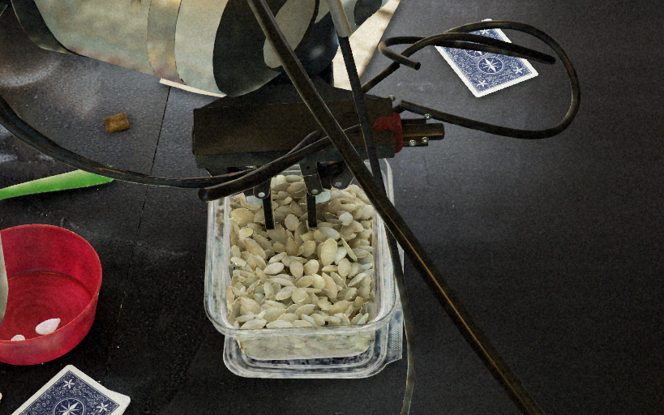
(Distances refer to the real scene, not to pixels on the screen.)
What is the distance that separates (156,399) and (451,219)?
28.7 centimetres

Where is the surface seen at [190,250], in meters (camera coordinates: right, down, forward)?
(-0.114, 0.035, 1.348)

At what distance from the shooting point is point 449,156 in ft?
4.62

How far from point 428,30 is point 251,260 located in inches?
14.02

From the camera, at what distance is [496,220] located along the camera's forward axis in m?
1.36

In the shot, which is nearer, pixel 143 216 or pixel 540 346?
pixel 540 346

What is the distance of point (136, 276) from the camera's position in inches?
52.43

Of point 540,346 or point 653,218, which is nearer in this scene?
point 540,346

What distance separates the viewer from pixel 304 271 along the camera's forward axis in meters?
1.27

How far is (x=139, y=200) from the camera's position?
1390 mm

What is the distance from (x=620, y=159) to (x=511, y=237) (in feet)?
0.42

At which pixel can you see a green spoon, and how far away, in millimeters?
(84, 181), 1400 millimeters

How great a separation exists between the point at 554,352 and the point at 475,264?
0.11 metres

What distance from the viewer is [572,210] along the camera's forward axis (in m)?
1.36

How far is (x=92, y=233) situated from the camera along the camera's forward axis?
1.37 metres

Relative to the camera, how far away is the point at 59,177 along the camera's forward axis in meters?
1.40

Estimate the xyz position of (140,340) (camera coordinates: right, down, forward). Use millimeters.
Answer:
(-147, 102, 1286)

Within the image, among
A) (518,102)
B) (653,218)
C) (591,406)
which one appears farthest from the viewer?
(518,102)
